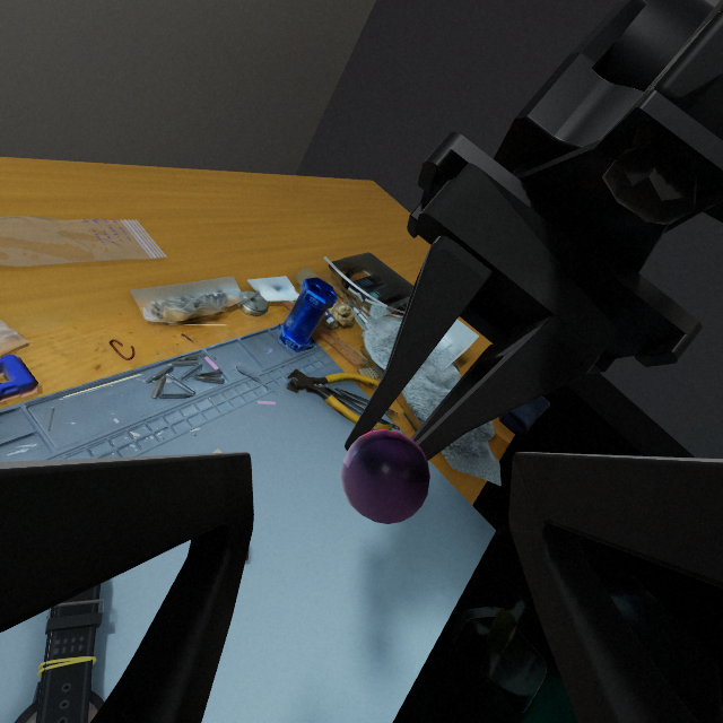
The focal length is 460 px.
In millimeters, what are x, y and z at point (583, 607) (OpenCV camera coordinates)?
(30, 33, 61)

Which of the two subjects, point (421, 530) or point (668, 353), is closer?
point (668, 353)

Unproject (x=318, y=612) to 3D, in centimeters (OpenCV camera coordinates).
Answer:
(-3.1, 18.0, 32.7)

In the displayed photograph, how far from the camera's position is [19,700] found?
223 millimetres

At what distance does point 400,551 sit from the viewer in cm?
40.0

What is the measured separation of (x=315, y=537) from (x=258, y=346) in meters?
0.21

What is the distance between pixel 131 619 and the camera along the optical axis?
0.27 m

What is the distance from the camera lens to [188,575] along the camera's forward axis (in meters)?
0.06

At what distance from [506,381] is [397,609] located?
0.29m

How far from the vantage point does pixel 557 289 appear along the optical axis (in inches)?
5.55

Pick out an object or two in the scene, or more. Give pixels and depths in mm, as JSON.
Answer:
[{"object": "blue hexagonal column", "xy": [316, 301], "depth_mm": 474}, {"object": "blue holder block", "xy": [17, 383], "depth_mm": 321}, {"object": "ruler", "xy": [320, 330], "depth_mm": 572}, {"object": "clear zip plastic bag", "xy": [72, 235], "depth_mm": 446}, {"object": "yellow handled pliers", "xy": [308, 383], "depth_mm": 480}]

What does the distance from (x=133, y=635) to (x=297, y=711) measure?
0.358 ft

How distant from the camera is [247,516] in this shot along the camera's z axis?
0.08m

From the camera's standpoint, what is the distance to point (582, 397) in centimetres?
167.4

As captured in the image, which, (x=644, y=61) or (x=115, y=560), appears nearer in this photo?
(x=115, y=560)

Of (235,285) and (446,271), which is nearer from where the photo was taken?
(446,271)

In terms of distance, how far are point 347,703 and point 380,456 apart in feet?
0.90

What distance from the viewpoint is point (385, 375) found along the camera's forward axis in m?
0.15
